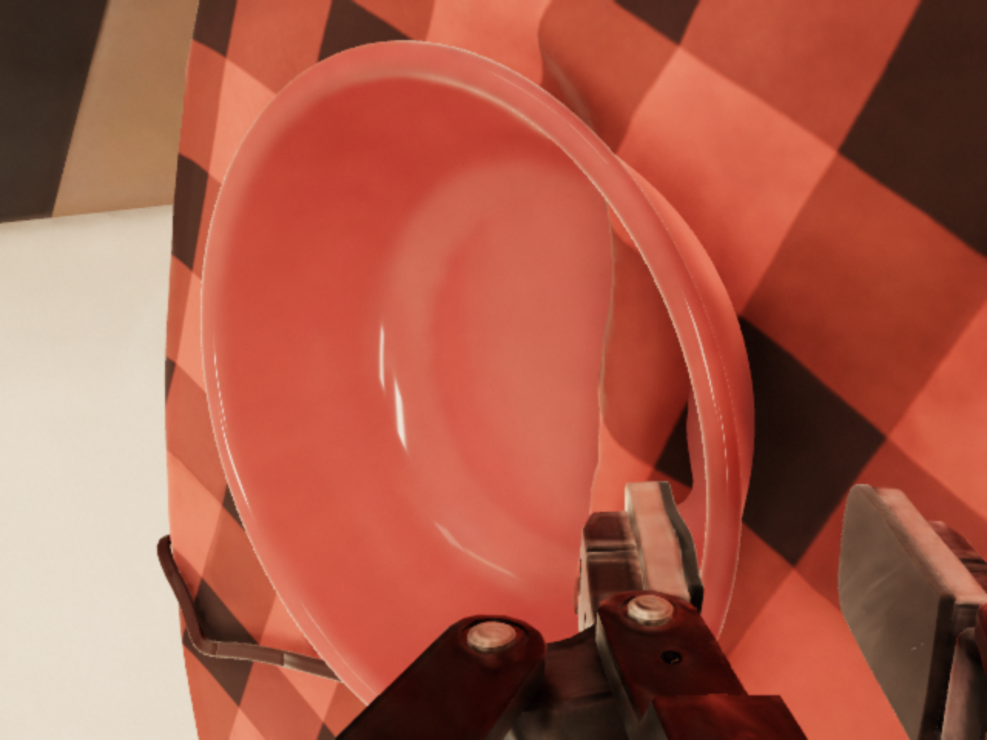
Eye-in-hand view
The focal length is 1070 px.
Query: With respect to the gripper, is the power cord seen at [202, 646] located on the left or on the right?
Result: left
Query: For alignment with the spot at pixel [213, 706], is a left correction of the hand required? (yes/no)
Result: yes
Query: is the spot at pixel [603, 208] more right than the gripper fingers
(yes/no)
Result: no
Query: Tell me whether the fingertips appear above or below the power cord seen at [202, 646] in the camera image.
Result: above
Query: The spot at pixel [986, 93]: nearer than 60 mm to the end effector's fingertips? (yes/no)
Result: no
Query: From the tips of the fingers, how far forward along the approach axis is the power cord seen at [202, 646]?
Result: 20.9 cm
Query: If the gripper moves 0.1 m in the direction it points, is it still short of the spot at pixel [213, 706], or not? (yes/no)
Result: yes
